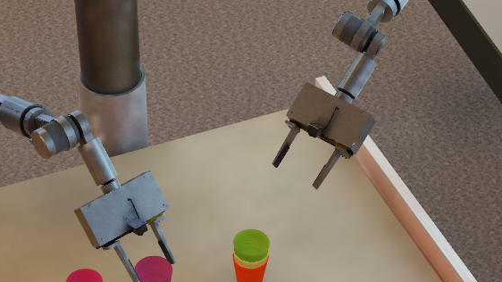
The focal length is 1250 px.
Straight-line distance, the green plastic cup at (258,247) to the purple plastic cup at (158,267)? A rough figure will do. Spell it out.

twenty-four centimetres

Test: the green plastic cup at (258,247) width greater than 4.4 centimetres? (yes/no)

yes

